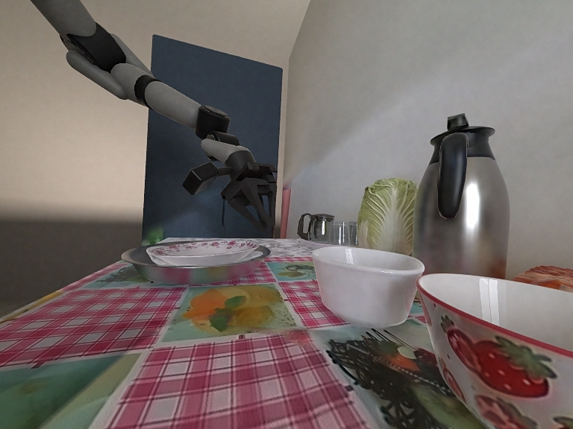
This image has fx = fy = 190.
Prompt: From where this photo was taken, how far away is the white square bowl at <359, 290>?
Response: 17.0 cm

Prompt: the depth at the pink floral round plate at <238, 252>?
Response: 29.3 cm

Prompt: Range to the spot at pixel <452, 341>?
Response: 9.9 cm

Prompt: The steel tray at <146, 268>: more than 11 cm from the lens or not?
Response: yes

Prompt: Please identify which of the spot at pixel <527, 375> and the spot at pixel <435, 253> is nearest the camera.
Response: the spot at pixel <527, 375>

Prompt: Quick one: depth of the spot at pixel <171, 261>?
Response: 28.3 cm

